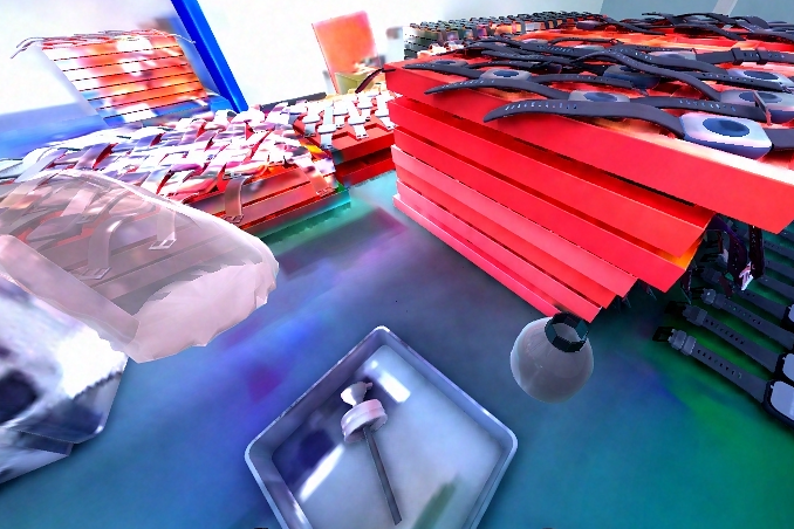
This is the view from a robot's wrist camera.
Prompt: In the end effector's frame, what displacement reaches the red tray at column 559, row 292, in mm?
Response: Right: 141 millimeters, then up: 29 millimeters, then forward: 181 millimeters.

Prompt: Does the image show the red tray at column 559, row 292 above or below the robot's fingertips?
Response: Above.

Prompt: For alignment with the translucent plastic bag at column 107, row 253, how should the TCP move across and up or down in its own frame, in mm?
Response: Left: 264 millimeters, then up: 78 millimeters.

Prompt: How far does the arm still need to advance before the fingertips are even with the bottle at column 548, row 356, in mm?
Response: 104 millimeters.

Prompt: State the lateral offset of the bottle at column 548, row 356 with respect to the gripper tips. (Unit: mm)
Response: Right: 100 millimeters.

